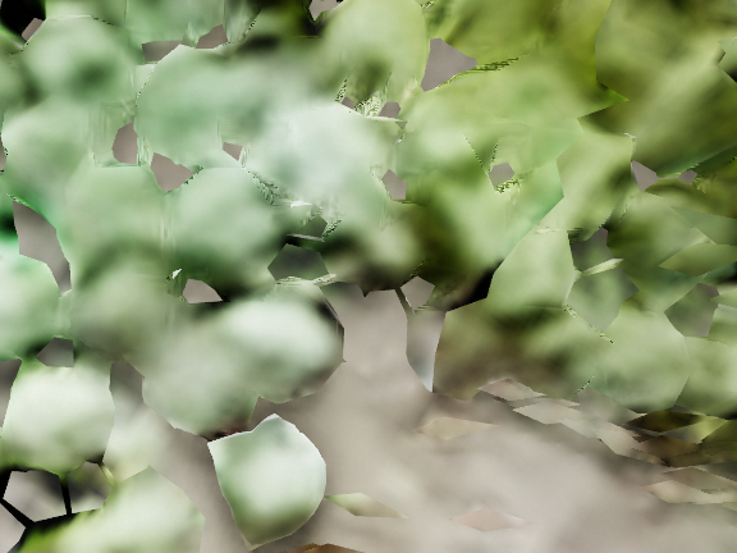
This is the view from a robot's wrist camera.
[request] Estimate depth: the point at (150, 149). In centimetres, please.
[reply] That's 9.3 cm.
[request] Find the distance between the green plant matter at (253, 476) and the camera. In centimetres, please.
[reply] Maybe 8.2 cm.
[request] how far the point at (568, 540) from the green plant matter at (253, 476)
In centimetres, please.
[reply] Close to 3.8 cm.
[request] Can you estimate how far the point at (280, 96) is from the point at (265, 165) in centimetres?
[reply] 0.8 cm
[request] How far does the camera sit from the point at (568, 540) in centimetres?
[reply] 9.3 cm, roughly.
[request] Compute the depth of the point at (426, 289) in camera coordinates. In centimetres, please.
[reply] The point at (426, 289) sits about 9.5 cm away.
